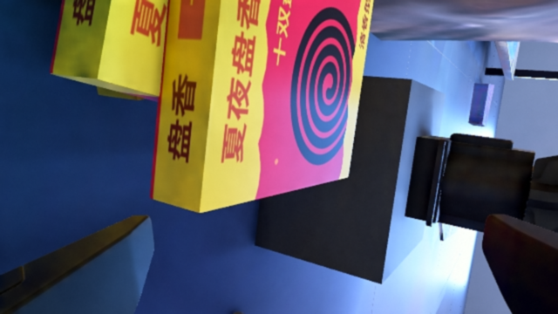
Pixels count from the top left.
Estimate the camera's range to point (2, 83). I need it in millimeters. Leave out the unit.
163
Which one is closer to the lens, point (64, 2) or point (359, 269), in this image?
point (64, 2)
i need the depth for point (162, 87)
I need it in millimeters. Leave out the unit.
145
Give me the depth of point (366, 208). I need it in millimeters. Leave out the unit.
299
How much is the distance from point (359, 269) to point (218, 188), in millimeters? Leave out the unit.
189
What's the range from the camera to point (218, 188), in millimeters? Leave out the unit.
146
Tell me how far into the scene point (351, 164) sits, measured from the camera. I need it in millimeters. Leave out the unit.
302
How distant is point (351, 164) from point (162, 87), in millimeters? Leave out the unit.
184
